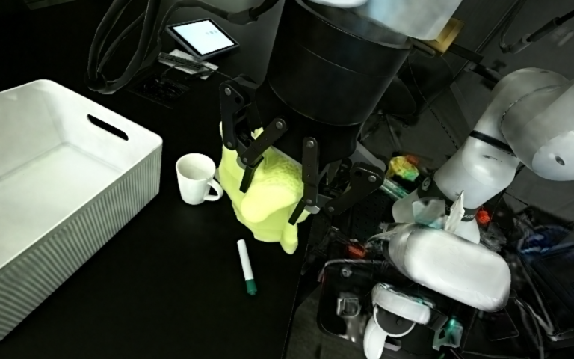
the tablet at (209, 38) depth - 43.5 in
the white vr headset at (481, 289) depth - 14.4 in
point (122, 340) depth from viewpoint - 16.7 in
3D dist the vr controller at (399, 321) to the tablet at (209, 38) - 47.2 in
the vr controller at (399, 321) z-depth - 16.3 in
